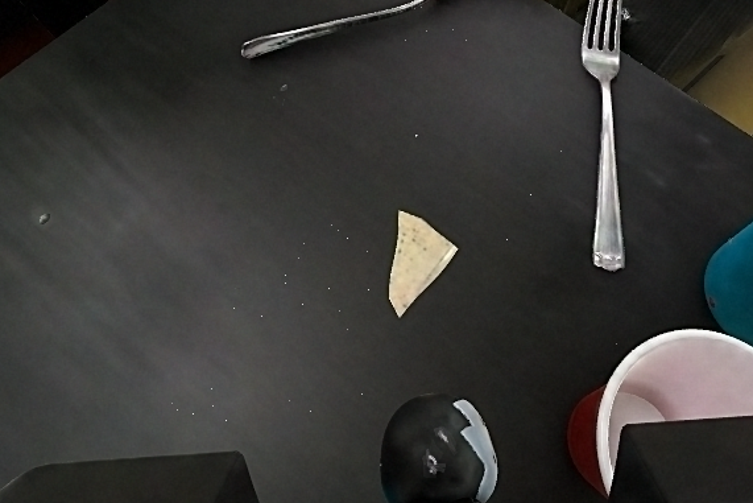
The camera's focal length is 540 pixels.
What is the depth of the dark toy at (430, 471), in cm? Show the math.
Physical span ≈ 3.0 cm
Edge pixels: (381, 475), (497, 467)
Span in pixels = √((497 - 381)² + (475 - 467)²) = 116 px
Distance = focal length · physical span / span in pixels = 540 · 3.0 / 116 = 14.0 cm
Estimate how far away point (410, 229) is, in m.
0.301
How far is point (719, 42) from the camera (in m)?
1.283
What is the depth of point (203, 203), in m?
0.298
